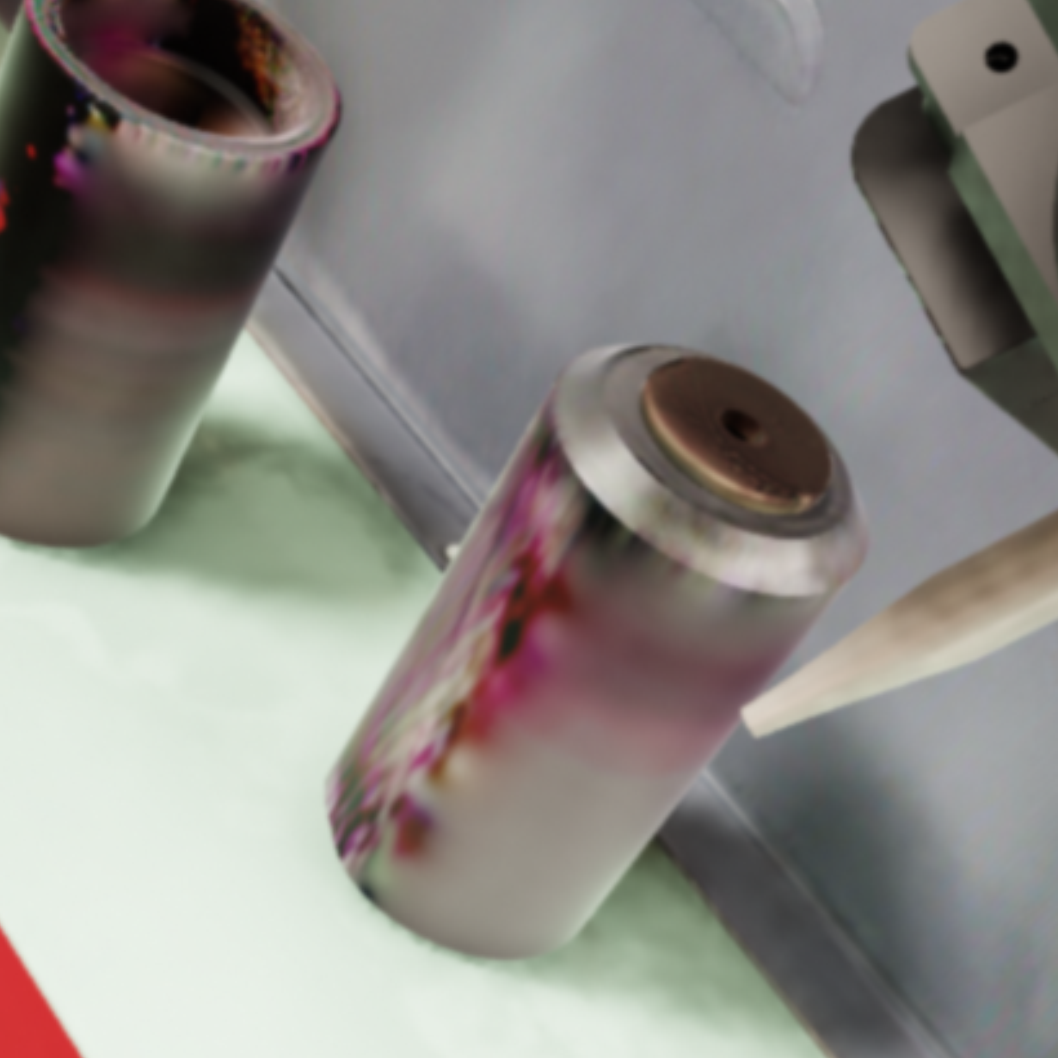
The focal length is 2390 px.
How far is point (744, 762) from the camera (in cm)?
44.4
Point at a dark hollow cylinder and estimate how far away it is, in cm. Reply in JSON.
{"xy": [145, 272], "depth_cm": 38.1}
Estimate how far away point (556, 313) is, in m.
0.457
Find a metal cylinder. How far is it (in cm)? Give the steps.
Pixel: (625, 698)
Opposite edges: (443, 570), (727, 740)
Span in pixels = sqrt((727 - 443)^2 + (740 - 570)^2) = 331 px
Actual span: about 5.1 cm
Depth = focal length * actual span / span in pixels = 2390 * 5.1 / 331 = 36.8 cm
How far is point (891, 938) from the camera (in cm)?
42.8
